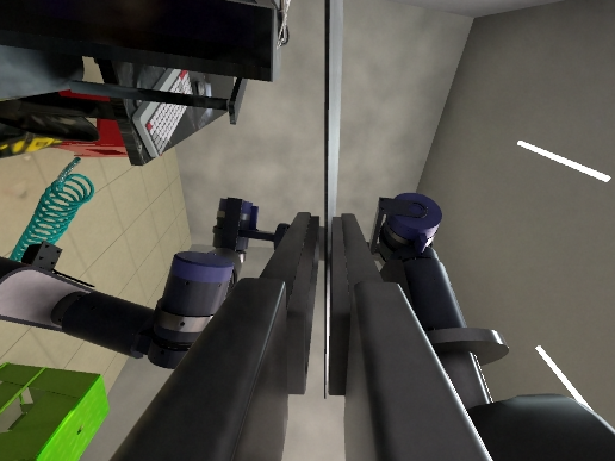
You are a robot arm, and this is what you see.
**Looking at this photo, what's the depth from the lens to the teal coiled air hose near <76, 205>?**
65.8 centimetres

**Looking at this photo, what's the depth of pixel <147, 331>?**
29.2 centimetres

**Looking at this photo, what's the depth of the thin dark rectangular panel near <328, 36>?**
3.5 centimetres

